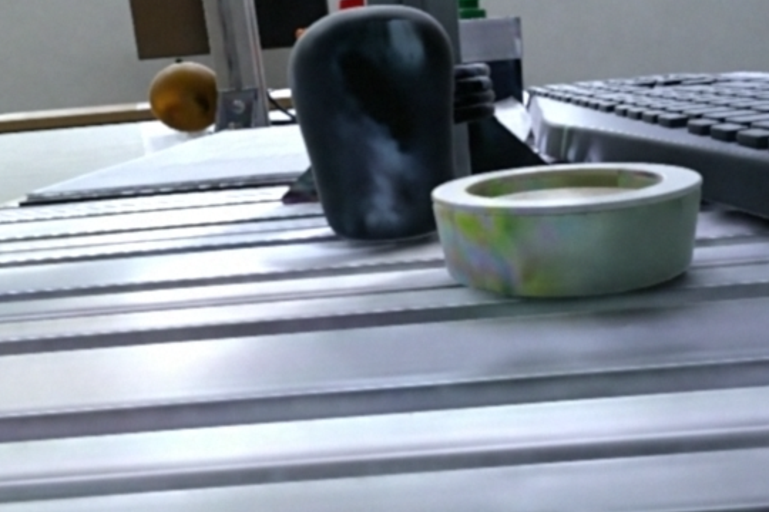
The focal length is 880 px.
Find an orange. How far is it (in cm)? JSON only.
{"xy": [173, 98], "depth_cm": 68.6}
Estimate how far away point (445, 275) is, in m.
0.186
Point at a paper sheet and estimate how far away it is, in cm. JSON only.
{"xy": [237, 147], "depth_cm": 49.8}
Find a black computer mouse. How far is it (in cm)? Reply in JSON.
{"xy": [385, 140], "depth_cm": 21.5}
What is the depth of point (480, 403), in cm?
12.5
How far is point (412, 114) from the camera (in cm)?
21.8
